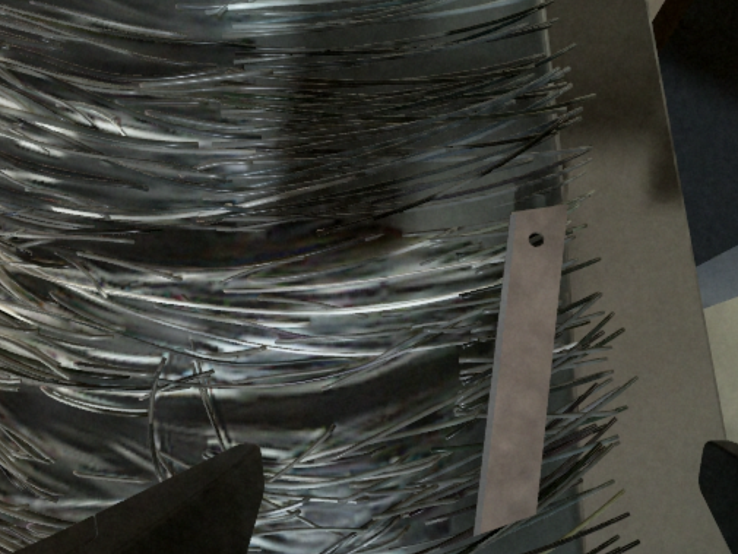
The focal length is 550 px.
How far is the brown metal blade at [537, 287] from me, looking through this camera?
17.7 centimetres
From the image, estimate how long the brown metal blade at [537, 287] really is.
10.1 centimetres
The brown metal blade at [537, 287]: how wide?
1.8 centimetres
